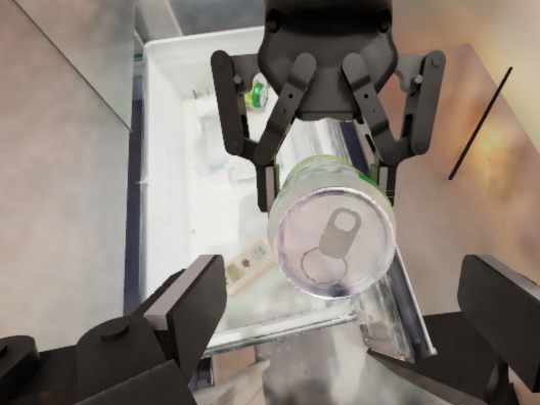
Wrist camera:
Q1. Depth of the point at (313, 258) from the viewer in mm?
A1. In camera coordinates, the point at (313, 258) has a depth of 128 mm.

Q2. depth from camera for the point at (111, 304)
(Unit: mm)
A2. The range from the camera to the point at (111, 304) is 356 mm.

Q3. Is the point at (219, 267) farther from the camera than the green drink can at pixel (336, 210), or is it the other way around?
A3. Between the point at (219, 267) and the green drink can at pixel (336, 210), the one lying at greater depth is the green drink can at pixel (336, 210).

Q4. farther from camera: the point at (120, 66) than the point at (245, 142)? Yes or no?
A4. yes

